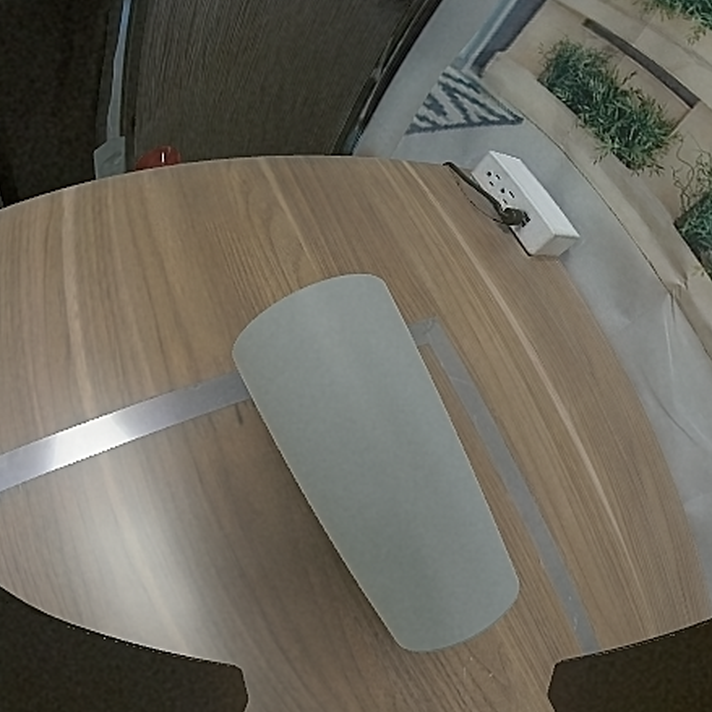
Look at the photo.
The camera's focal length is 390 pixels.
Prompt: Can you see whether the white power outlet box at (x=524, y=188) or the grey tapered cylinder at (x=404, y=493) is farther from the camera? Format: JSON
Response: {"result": "white power outlet box"}

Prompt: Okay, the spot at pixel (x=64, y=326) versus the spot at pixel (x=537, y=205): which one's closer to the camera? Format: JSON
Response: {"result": "spot at pixel (x=64, y=326)"}

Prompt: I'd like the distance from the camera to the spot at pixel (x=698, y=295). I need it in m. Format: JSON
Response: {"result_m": 0.305}

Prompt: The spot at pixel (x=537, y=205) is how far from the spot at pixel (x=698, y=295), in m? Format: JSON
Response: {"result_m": 0.208}

